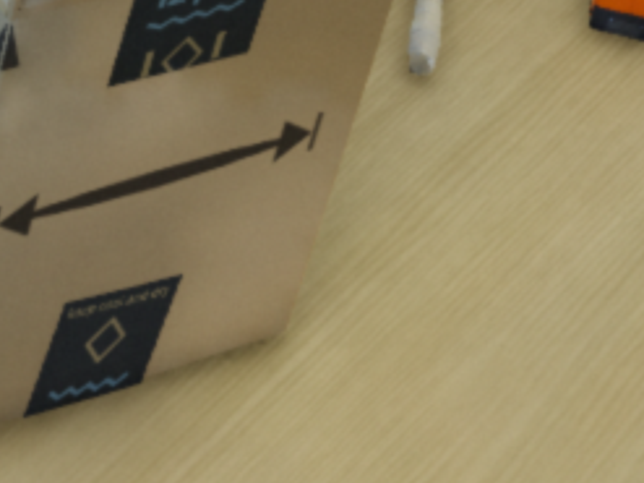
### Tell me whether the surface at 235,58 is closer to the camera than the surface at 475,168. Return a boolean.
true

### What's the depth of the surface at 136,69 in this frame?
about 1.5 meters

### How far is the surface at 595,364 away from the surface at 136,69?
about 0.3 meters

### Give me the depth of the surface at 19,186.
about 1.5 meters

